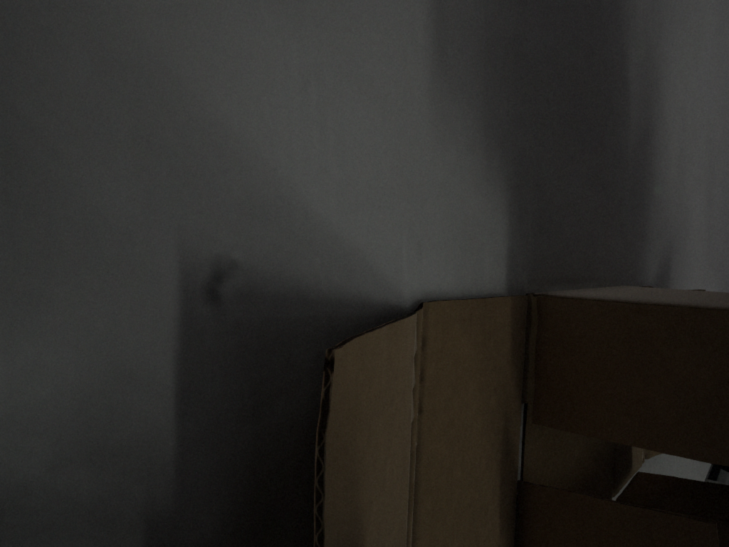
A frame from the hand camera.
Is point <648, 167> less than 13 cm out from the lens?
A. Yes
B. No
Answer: B. No
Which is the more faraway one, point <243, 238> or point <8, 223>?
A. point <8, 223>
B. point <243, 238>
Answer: B. point <243, 238>
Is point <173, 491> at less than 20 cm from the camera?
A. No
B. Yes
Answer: B. Yes
